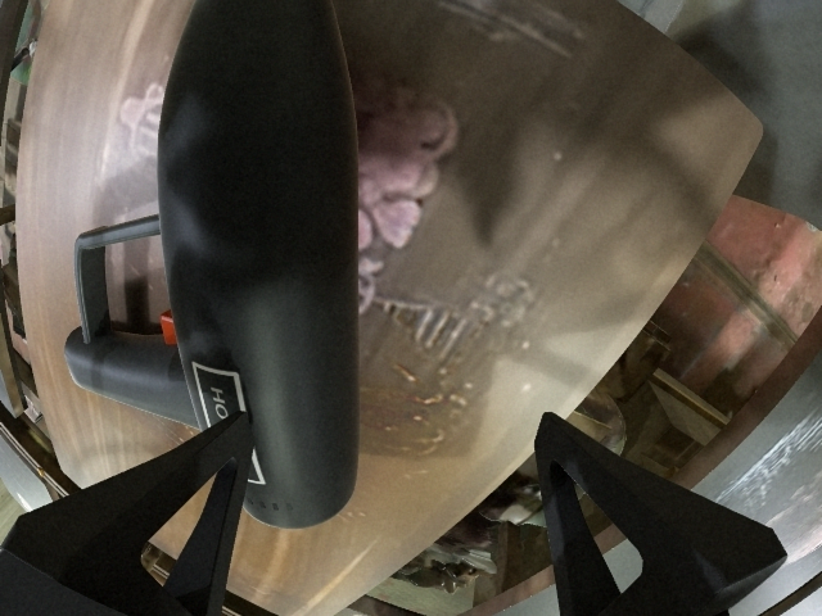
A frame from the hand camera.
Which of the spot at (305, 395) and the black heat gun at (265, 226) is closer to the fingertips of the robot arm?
the spot at (305, 395)
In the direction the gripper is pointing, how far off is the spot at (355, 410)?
3.1 centimetres
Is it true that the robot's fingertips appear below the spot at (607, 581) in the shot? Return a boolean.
false
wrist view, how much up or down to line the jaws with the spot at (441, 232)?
up by 4.1 centimetres
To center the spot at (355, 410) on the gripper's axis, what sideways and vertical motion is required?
left by 1.6 centimetres and down by 1.9 centimetres
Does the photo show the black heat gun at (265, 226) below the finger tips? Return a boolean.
false
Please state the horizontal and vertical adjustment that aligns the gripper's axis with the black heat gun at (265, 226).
left by 3.2 centimetres and up by 5.9 centimetres
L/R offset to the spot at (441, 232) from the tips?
right by 1.8 centimetres
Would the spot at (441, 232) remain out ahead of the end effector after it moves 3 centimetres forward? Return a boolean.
true
